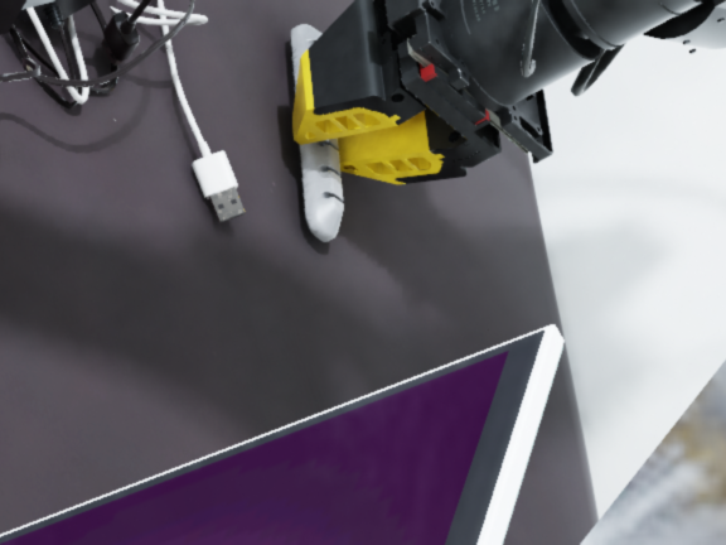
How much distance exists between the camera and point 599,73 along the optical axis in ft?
5.63

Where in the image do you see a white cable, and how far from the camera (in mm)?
(214, 183), 1619 mm

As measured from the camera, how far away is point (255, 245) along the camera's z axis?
5.392ft

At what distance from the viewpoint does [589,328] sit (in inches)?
73.76

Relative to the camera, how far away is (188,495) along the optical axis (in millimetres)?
1014

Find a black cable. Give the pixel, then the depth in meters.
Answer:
[115,48], 1.587 meters

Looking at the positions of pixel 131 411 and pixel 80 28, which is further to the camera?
pixel 80 28

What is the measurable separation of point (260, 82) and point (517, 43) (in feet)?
0.46

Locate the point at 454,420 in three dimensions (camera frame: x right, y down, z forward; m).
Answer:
(0.024, 0.038, 0.967)

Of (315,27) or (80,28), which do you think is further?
(315,27)

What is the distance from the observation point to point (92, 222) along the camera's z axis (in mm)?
1533

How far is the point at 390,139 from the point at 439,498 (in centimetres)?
78.1

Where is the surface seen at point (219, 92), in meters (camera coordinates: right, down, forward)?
(-0.065, -0.081, 1.680)

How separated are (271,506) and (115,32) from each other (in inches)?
24.60

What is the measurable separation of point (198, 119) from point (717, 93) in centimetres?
34.8

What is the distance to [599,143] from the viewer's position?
1.93m

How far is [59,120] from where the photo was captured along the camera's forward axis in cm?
154.8

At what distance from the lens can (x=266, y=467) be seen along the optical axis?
1003 mm
